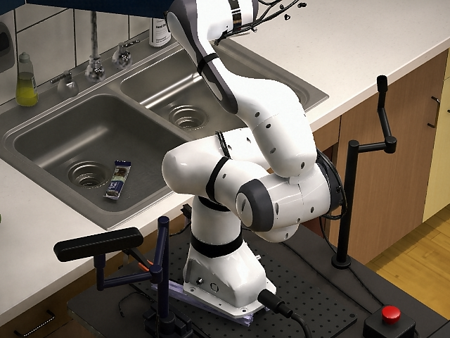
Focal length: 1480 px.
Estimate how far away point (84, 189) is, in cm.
394.0
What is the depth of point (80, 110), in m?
4.045
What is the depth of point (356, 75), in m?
4.175
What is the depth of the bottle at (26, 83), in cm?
405.1
